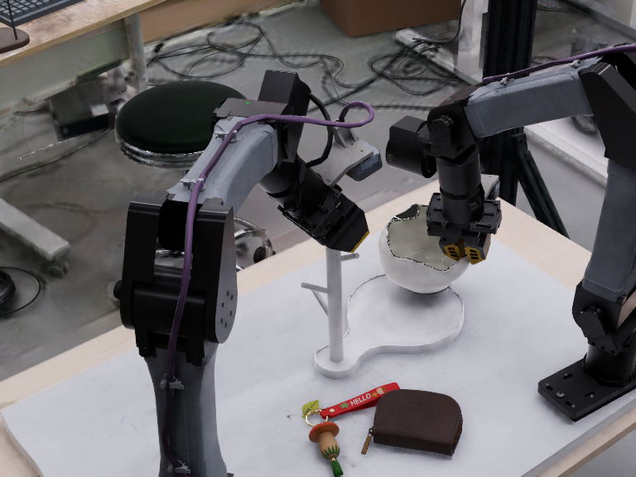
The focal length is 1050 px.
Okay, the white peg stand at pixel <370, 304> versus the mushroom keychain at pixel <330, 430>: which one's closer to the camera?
The mushroom keychain
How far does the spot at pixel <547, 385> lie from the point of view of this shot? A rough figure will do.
Approximately 1.4 meters
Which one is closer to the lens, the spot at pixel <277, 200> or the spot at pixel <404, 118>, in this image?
The spot at pixel <277, 200>
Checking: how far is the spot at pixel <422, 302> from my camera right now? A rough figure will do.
Approximately 1.5 meters
